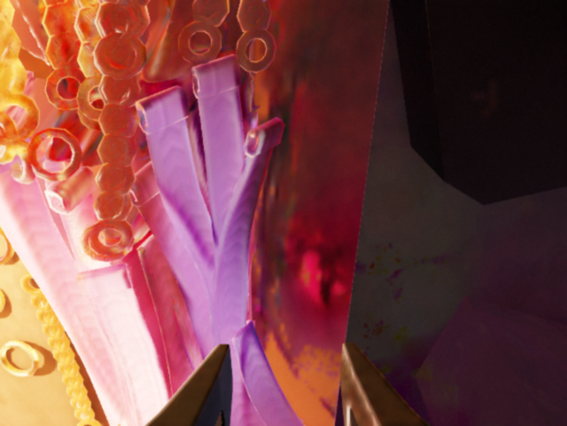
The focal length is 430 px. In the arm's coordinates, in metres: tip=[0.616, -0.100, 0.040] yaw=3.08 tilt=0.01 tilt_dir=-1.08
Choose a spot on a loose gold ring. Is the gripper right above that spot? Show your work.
Loose gold ring: at (19, 374)
Spot straight below the gripper: (286, 177)
Error right in the picture ≈ -0.180 m
Error up in the picture ≈ -0.135 m
Picture right, in the arm's axes = (cos(yaw), sin(yaw)) = (cos(3.08), sin(3.08)) = (-0.998, 0.062)
Picture up, in the arm's axes = (-sin(yaw), cos(yaw)) = (-0.062, -0.998)
Move = error right · picture right + error up · picture up = -0.180 · (-0.998, 0.062) + (-0.135) · (-0.062, -0.998) = (0.188, 0.124) m
Target = tip + move = (0.616, -0.100) + (0.188, 0.124) = (0.804, 0.024) m
Length of the move = √(0.188² + 0.124²) = 0.225 m
Lined up (within 0.02 m)? 0.225 ≥ 0.02, so no
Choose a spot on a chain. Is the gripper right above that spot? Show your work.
Chain: at (72, 381)
Spot straight below the gripper: (286, 177)
Error right in the picture ≈ -0.147 m
Error up in the picture ≈ -0.142 m
Picture right, in the arm's axes = (cos(yaw), sin(yaw)) = (cos(3.08), sin(3.08)) = (-0.998, 0.062)
Picture up, in the arm's axes = (-sin(yaw), cos(yaw)) = (-0.062, -0.998)
Move = error right · picture right + error up · picture up = -0.147 · (-0.998, 0.062) + (-0.142) · (-0.062, -0.998) = (0.156, 0.133) m
Target = tip + move = (0.616, -0.100) + (0.156, 0.133) = (0.772, 0.033) m
Length of the move = √(0.156² + 0.133²) = 0.205 m
Lined up (within 0.02 m)? 0.205 ≥ 0.02, so no
